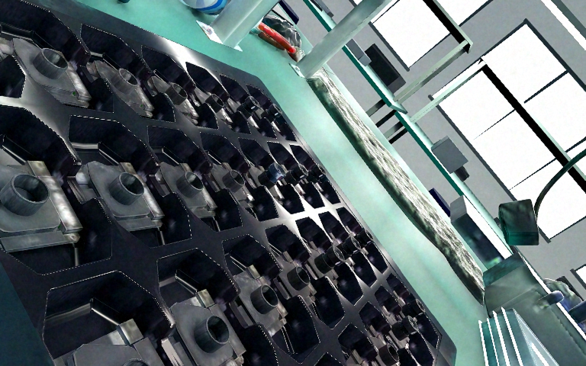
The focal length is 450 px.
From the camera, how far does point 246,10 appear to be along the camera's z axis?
21.90 inches

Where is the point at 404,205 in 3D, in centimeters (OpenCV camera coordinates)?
(20.1, 4.1, 81.4)

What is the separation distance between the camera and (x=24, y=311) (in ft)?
0.430

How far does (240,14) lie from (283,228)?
349 millimetres

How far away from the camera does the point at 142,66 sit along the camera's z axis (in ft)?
0.993

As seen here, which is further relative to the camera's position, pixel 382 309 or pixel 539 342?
pixel 539 342

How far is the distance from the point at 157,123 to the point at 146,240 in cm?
7.8

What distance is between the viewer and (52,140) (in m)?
0.192

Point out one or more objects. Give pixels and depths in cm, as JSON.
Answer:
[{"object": "metal post", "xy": [247, 14], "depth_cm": 55.7}]

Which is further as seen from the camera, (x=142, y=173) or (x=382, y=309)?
(x=382, y=309)

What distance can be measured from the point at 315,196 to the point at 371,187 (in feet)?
1.056

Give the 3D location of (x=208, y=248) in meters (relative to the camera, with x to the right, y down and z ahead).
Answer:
(-0.042, 0.033, 0.224)

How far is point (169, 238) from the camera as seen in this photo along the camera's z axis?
229 mm

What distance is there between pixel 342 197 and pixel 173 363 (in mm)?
320

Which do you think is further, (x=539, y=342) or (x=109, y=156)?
(x=539, y=342)

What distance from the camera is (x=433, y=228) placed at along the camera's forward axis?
0.842 meters

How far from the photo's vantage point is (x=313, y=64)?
880mm

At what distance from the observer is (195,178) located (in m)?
0.266
